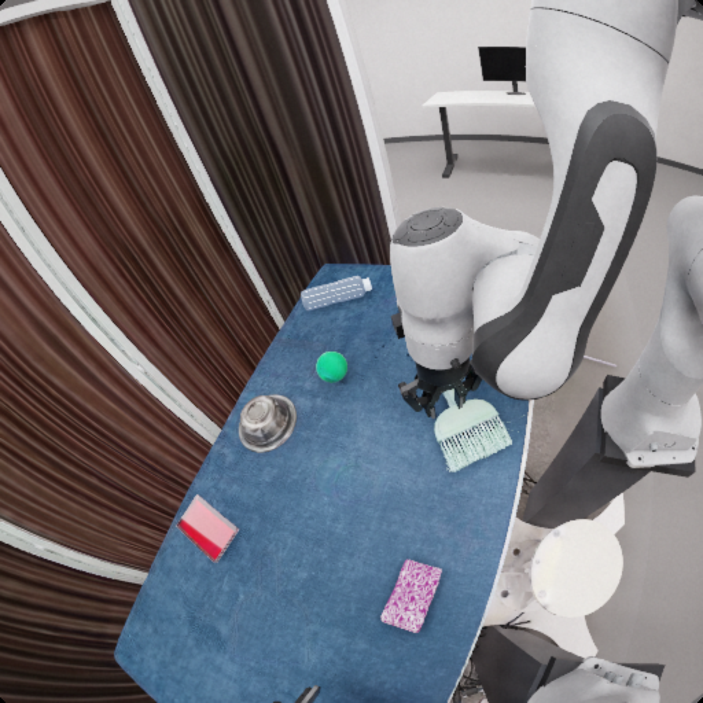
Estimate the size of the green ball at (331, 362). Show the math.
Real size ≈ 6.3 cm
Edge pixels: (331, 351), (331, 383)
Size in the image = 383 - 351 = 32 px
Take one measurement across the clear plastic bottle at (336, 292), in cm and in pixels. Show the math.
Real size ≈ 16.0 cm
Edge pixels: (302, 301), (363, 285)
Size in the image = sqrt((363 - 302)^2 + (301 - 285)^2) = 63 px
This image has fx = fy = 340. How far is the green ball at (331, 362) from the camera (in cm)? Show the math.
Distance from the camera = focal length * real size / size in the image = 340 * 6.3 / 32 = 66.9 cm
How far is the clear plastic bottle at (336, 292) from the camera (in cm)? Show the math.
Distance from the camera = focal length * real size / size in the image = 340 * 16.0 / 63 = 86.3 cm
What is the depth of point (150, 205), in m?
0.678
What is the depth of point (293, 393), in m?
0.720
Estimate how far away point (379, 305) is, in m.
0.827
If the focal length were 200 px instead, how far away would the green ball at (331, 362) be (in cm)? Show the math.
Distance from the camera = focal length * real size / size in the image = 200 * 6.3 / 32 = 39.4 cm
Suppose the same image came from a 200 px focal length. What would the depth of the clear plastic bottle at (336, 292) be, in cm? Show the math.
Distance from the camera = focal length * real size / size in the image = 200 * 16.0 / 63 = 50.8 cm
